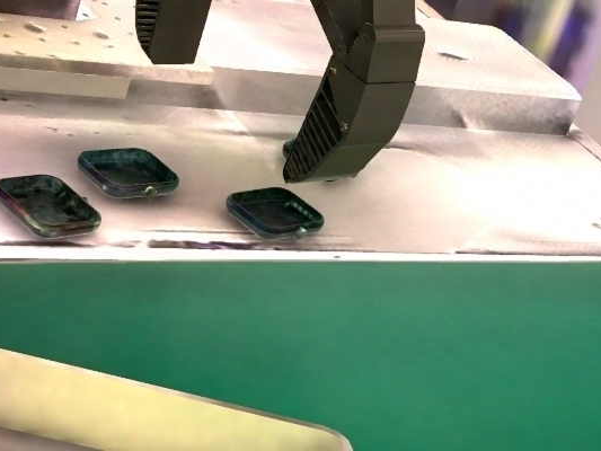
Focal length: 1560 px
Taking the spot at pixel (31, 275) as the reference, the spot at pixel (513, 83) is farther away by 41.2 centimeters.
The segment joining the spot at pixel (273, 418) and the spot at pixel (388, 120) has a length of 14.4 centimeters.
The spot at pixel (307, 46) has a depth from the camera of 95.7 centimeters.
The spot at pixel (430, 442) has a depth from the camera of 58.8 centimeters.
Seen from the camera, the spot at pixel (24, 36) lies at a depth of 80.2 centimeters.
